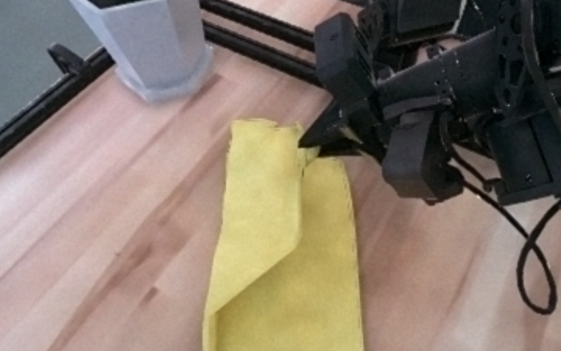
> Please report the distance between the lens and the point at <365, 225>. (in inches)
16.4
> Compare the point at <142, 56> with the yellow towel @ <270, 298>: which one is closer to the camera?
yellow towel @ <270, 298>
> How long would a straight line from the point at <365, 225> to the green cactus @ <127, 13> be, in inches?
13.2
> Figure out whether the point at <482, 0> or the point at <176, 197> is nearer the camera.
point at <176, 197>
